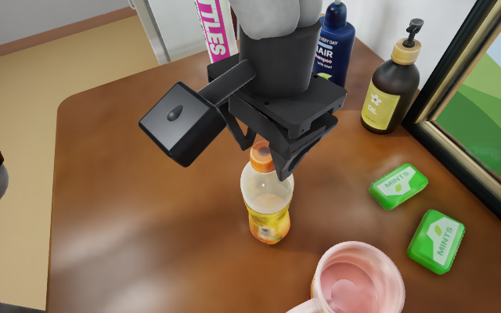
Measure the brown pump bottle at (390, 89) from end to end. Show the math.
Real size ≈ 20.7 cm
Opposite edges: (371, 133), (422, 20)
Apparent size = √((422 − 371)² + (133 − 20)²) = 124 px
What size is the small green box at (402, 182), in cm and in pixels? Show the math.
Real size ≈ 8.7 cm
Opposite edges: (375, 200), (419, 172)
Apparent size = √((419 − 375)² + (200 − 172)²) = 52 px
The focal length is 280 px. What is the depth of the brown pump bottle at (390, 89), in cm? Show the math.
Distance from the camera = focal length × real size ÷ apparent size = 280 × 20.7 ÷ 124 = 46.7 cm
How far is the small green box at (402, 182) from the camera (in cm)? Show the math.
Distance from the camera = focal length × real size ÷ apparent size = 280 × 8.7 ÷ 52 = 46.8 cm
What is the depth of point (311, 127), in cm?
22.0
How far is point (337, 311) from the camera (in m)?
0.373
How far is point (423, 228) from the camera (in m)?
0.412
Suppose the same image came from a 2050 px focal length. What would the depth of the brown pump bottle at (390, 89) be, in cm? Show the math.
Distance from the camera = focal length × real size ÷ apparent size = 2050 × 20.7 ÷ 124 = 342.2 cm
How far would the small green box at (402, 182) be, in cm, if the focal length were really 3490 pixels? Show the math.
Distance from the camera = focal length × real size ÷ apparent size = 3490 × 8.7 ÷ 52 = 583.9 cm
